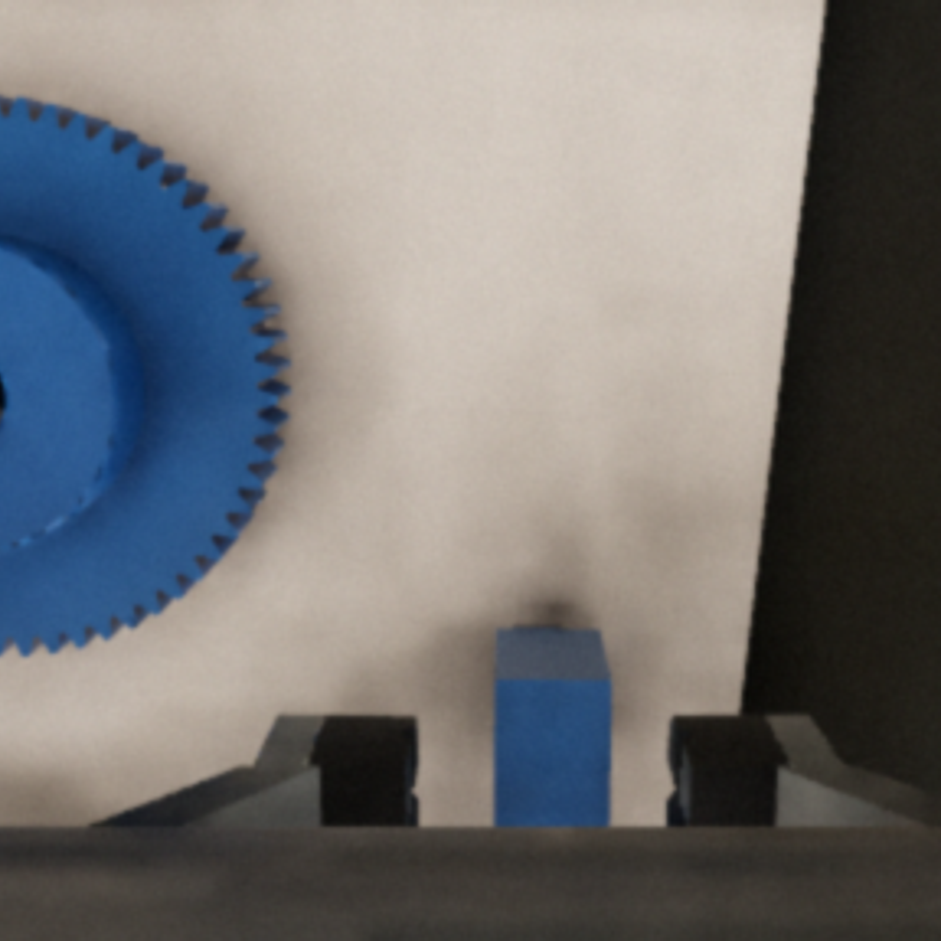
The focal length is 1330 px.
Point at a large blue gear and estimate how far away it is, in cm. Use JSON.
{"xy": [112, 419], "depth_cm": 13.6}
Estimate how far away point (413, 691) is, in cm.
16.3
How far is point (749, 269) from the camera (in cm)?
15.4
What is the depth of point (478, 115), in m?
0.151
